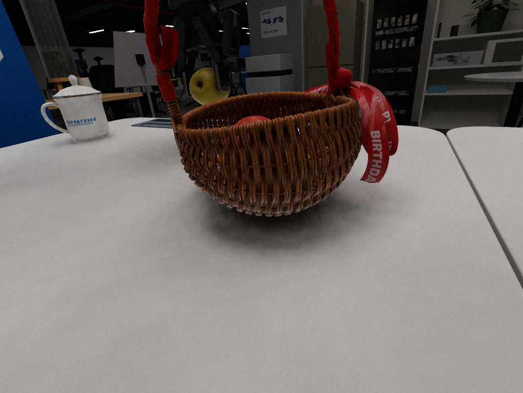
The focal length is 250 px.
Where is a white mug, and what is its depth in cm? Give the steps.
Position in the image: (87, 112)
Edges: (73, 97), (77, 141)
Apparent size = √((77 - 73)² + (141 - 97)²) = 44 px
Real size ≈ 9.8 cm
Depth = focal length × real size / apparent size = 250 × 9.8 / 44 = 55.7 cm
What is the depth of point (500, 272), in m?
0.152
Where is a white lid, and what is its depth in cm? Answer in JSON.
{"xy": [62, 93], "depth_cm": 51.7}
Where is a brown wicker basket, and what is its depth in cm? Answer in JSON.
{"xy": [338, 131], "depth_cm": 17.7}
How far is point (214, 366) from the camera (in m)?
0.115
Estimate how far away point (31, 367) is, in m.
0.121
